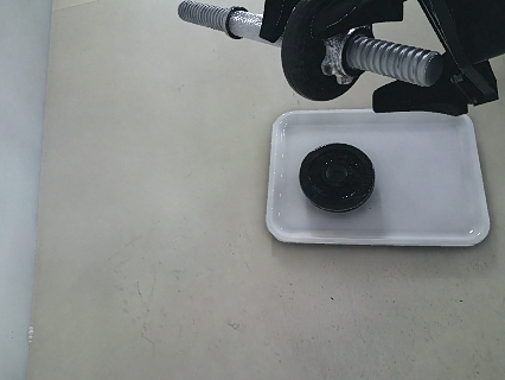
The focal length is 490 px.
required jaw opening for the black plate located at (332, 194) (cm): 9.2
spatial distance the black plate located at (332, 194) to the silver dumbbell bar located at (377, 56) (cm): 26.3
